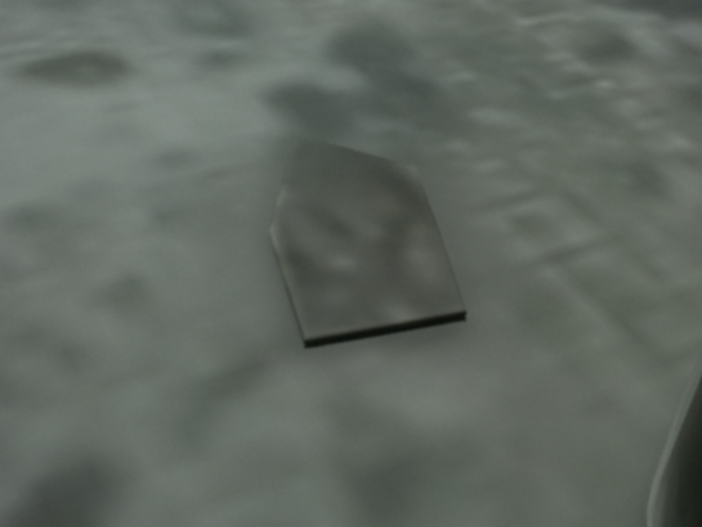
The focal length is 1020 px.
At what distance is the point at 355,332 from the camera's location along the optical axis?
0.200 meters

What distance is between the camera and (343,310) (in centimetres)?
20.3

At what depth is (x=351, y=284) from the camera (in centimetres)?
21.0

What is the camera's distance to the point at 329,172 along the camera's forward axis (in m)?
0.241

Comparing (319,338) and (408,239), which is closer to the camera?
(319,338)

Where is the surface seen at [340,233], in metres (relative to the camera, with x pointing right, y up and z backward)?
(-0.002, 0.007, -0.223)

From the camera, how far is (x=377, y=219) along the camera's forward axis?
0.227m

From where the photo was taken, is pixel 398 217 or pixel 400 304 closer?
pixel 400 304

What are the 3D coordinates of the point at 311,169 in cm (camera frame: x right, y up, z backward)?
(-0.9, 2.2, -24.1)

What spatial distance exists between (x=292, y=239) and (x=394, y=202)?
0.027 metres

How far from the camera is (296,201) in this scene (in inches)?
9.10

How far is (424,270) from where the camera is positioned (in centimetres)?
21.4

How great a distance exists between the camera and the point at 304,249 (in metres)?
0.218

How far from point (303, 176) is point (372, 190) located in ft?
0.054

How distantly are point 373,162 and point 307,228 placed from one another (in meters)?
0.031

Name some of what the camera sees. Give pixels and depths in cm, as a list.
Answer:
- flat scrap [375, 237]: 22.2 cm

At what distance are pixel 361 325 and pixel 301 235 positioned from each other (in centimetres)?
3.1
